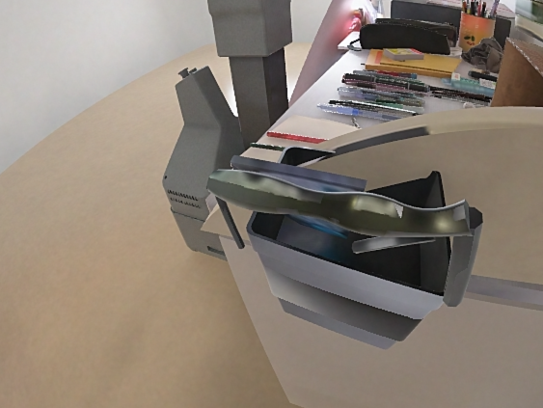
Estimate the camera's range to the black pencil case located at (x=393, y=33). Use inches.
23.4 inches
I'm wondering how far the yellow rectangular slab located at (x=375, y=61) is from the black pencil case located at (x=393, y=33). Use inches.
4.9 inches
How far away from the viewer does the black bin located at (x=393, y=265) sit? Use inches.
5.8 inches
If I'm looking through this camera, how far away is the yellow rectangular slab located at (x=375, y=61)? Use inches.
21.9 inches
